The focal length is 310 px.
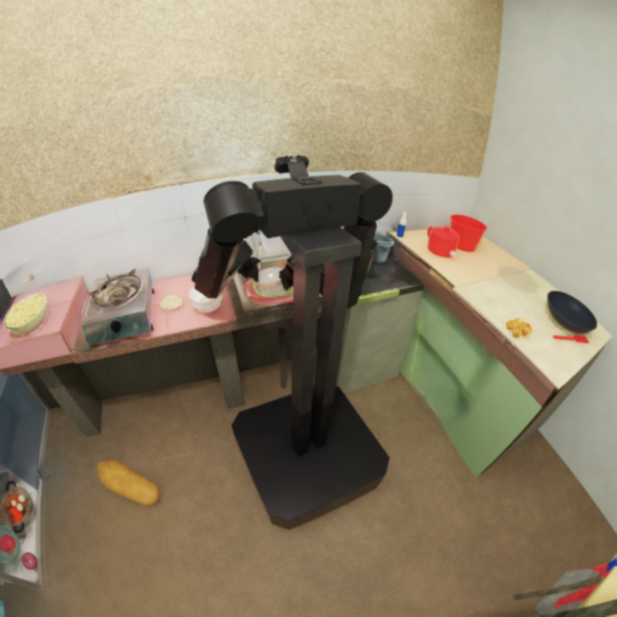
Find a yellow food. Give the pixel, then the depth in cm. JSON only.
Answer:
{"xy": [29, 308], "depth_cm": 88.8}

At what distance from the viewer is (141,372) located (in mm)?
1698

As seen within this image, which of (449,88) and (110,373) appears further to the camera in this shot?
(110,373)

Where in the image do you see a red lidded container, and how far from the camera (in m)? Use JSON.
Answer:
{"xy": [439, 247], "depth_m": 1.526}

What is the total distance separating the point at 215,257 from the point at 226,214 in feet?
0.626

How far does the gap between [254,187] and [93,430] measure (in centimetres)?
170.4

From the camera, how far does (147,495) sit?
1.197 meters

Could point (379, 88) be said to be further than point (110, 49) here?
Yes

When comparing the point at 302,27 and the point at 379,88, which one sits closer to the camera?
the point at 302,27

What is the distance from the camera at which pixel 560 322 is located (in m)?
1.068

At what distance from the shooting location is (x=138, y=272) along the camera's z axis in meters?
1.286

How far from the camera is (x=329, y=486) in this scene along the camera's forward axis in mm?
1194

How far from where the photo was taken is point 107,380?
1.630 m

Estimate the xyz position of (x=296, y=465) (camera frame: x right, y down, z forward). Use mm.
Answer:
(-54, 699, 1273)

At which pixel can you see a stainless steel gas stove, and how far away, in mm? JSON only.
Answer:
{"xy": [131, 314], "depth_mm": 1064}

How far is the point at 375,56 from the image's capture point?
110.3cm

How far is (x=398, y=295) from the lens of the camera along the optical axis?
152.1 cm

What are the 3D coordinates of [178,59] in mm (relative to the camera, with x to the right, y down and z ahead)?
(-504, -969, 867)

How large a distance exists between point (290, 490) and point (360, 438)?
419 millimetres

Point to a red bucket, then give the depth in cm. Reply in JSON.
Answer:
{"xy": [469, 237], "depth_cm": 157.4}

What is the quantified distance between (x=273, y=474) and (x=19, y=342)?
47.90 inches
